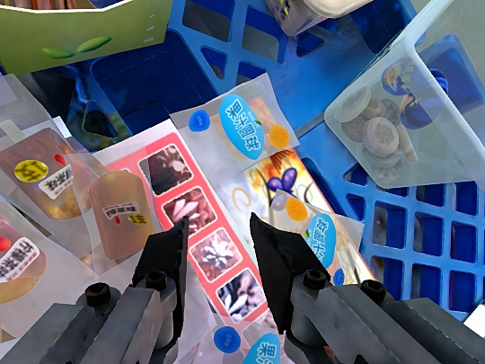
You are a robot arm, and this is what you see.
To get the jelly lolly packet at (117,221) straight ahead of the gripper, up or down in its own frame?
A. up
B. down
B.
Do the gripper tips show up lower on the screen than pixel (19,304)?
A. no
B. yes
A.
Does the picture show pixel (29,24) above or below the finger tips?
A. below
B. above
B.
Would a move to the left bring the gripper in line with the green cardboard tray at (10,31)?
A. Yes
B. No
A.
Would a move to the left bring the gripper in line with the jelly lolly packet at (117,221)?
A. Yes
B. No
A.
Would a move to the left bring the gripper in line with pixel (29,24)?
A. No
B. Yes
B.
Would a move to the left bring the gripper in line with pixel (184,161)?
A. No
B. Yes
B.
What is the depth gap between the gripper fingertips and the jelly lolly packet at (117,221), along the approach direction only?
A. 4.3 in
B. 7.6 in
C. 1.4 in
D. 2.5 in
C.
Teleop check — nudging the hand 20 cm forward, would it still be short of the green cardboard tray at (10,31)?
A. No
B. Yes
A.
